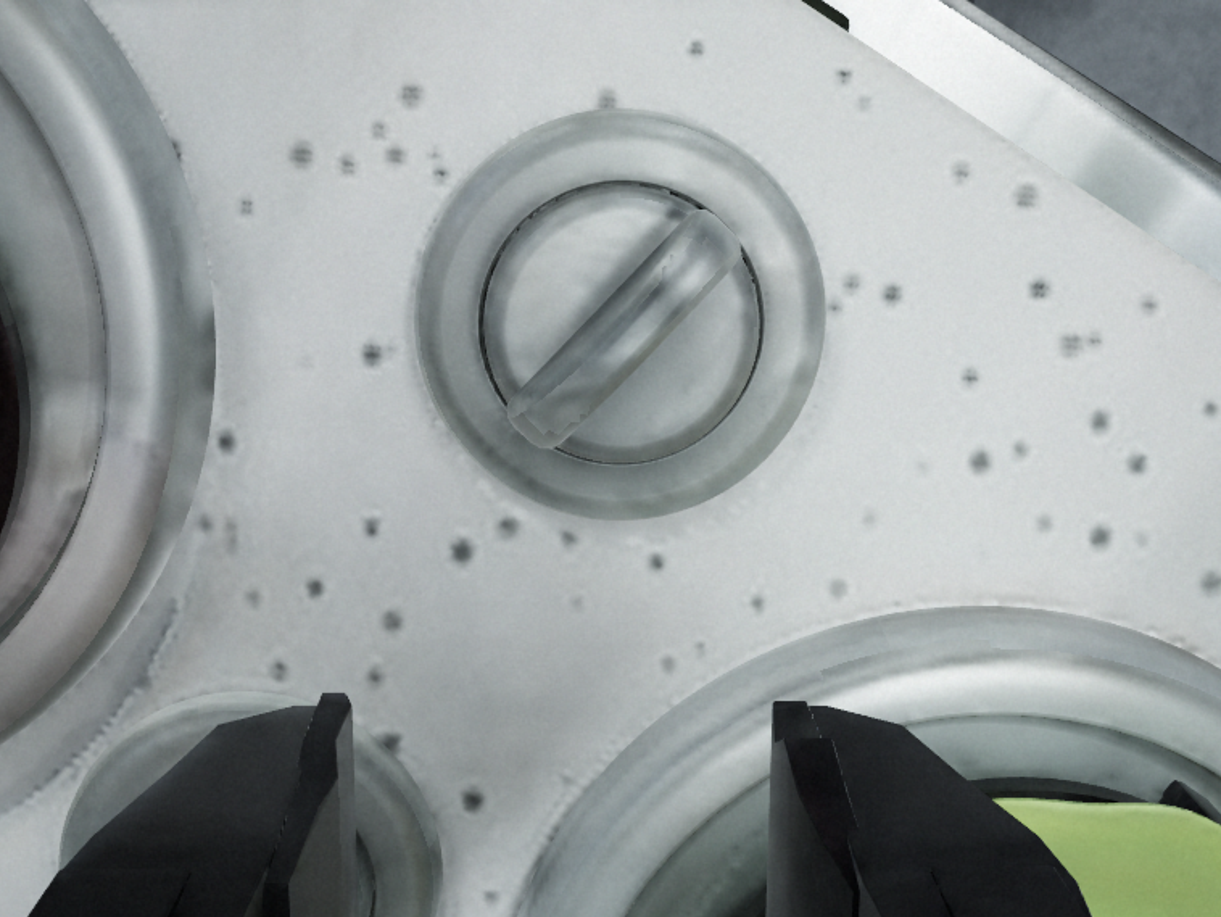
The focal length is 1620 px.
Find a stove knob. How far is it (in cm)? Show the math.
Location: (669, 337)
Endpoints: (620, 185), (620, 462)
Size in the image = 462 − 185 = 277 px
Actual size ≈ 3.5 cm
Depth = focal length × actual size / size in the image = 1620 × 3.5 / 277 = 20.5 cm
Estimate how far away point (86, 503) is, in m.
0.210
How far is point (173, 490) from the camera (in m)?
0.213
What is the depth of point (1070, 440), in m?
0.222
